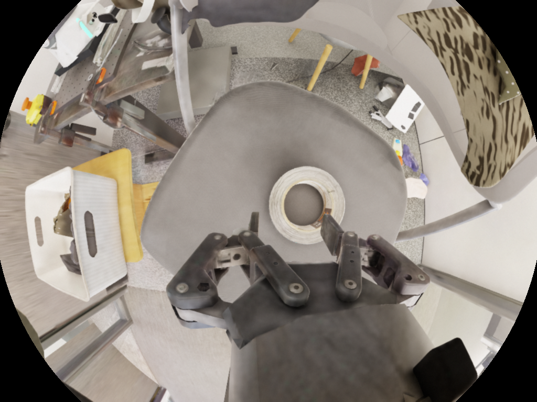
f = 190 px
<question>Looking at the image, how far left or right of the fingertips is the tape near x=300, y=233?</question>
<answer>Right by 0.030 m</answer>
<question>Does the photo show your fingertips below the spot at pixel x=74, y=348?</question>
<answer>No</answer>
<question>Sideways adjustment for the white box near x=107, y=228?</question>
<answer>Left by 0.407 m</answer>
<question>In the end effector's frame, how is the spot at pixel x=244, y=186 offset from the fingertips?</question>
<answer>Left by 0.059 m, down by 0.013 m and forward by 0.161 m</answer>
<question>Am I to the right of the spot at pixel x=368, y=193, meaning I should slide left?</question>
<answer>No</answer>
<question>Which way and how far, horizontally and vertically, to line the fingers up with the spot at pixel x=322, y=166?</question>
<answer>Right by 0.082 m and up by 0.021 m</answer>
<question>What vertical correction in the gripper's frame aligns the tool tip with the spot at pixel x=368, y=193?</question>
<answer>Down by 0.023 m</answer>
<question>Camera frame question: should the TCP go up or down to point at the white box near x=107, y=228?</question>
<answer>Down</answer>
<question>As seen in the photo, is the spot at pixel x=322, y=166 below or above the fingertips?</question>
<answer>Above</answer>
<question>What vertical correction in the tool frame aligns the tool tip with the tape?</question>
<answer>Down by 0.069 m</answer>
